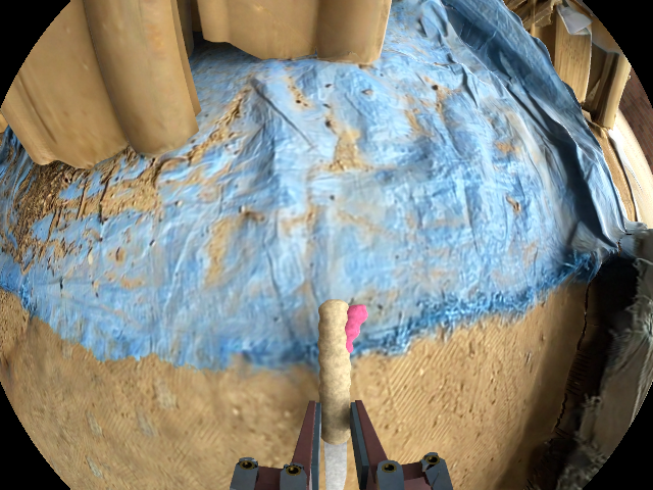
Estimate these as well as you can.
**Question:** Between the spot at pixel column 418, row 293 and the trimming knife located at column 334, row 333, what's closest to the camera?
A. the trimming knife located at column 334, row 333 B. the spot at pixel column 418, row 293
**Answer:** A

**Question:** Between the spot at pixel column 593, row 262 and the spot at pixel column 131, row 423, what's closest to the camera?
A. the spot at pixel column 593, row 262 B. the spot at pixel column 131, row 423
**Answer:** B

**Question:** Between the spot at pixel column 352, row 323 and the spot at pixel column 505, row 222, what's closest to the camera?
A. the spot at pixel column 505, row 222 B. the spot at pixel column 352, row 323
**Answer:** B

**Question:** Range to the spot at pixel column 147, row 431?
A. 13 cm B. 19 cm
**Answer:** A

